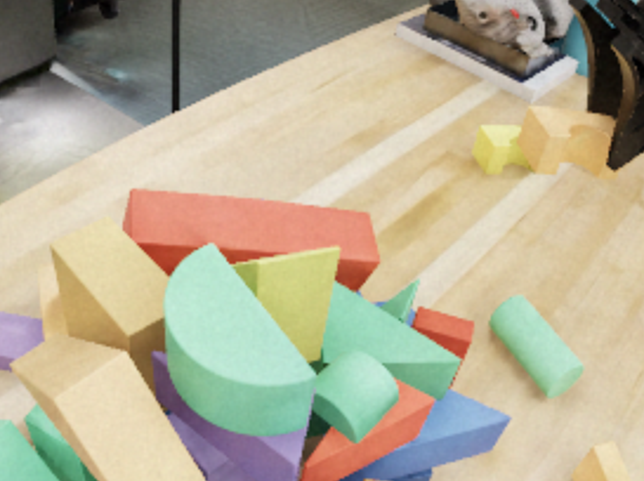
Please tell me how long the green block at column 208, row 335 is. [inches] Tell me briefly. It measures roughly 3.0 inches.
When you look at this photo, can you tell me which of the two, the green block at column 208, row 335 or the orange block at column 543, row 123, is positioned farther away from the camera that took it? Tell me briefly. I'd go with the orange block.
